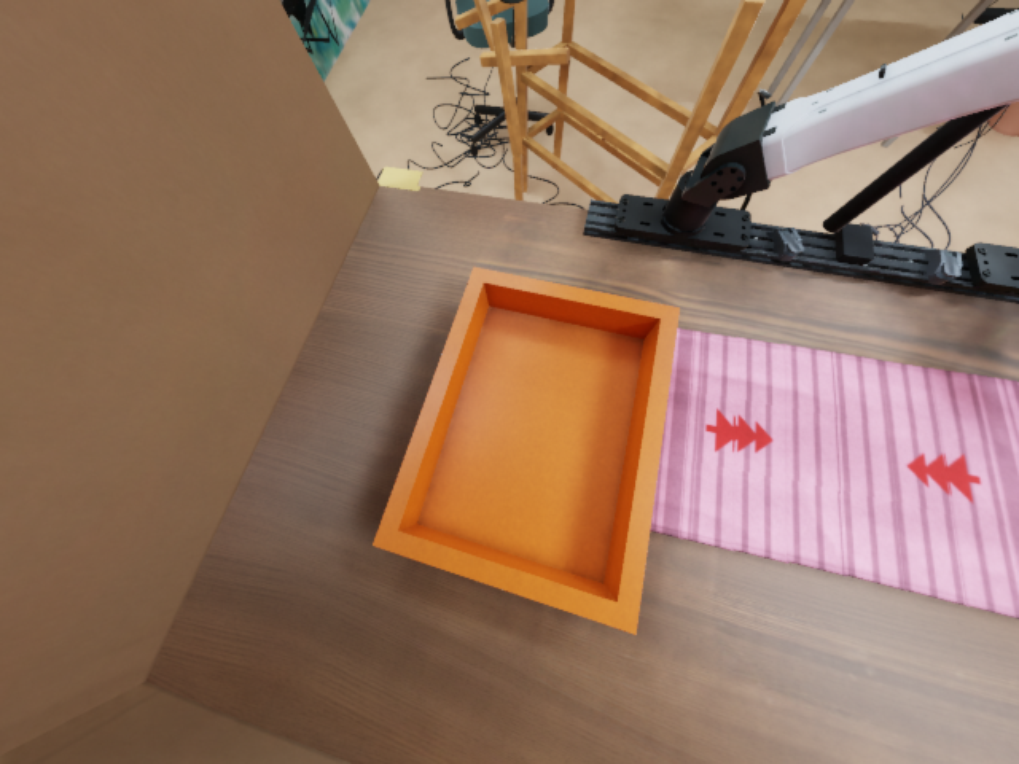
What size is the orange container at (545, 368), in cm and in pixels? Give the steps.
Real span ≈ 37.3 cm
Opposite edges: (504, 590), (604, 292)
Span in the image = √((604 − 504)² + (590 − 292)²) = 314 px
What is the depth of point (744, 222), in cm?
48.9
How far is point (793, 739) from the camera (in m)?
0.329
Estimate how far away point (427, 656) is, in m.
0.369
